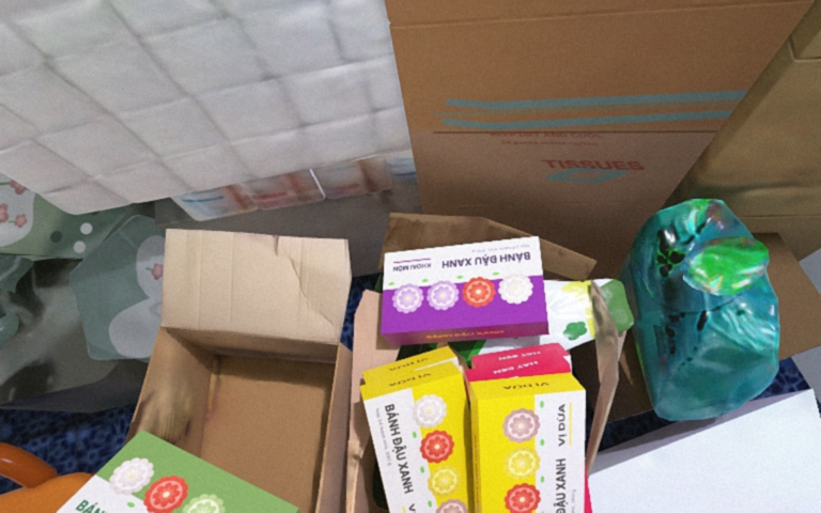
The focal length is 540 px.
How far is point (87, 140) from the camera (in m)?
0.666
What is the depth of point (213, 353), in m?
1.012
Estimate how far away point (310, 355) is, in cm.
92.2
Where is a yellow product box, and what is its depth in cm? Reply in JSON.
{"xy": [546, 408], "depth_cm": 66.3}
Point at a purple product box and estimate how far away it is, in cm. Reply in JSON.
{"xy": [419, 278], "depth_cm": 80.6}
